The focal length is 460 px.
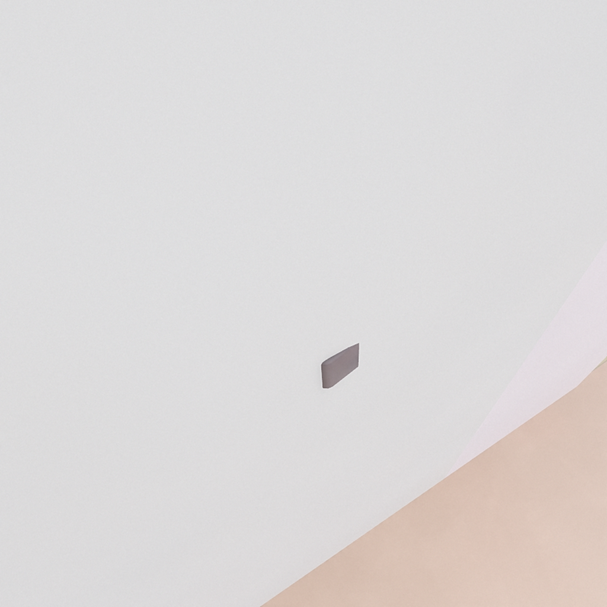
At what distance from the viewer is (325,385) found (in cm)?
30.4

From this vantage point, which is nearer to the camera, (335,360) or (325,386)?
(335,360)

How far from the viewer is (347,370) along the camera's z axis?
0.307 meters

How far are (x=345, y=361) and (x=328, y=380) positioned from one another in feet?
0.055

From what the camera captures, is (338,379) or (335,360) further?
(338,379)

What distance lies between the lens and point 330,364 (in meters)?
0.282

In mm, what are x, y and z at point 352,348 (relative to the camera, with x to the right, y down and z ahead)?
(30, 28, 286)

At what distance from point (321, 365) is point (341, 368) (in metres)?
0.020

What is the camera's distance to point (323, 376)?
0.293m

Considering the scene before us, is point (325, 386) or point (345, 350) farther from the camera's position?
point (325, 386)

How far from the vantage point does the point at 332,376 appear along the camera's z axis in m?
0.295

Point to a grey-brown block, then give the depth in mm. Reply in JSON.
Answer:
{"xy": [332, 373], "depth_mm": 293}

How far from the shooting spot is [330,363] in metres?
0.281

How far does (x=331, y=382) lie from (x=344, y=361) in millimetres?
19

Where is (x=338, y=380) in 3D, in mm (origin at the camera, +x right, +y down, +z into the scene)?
(23, 52, 308)

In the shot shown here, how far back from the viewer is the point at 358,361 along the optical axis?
308 millimetres

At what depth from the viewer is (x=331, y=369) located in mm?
287
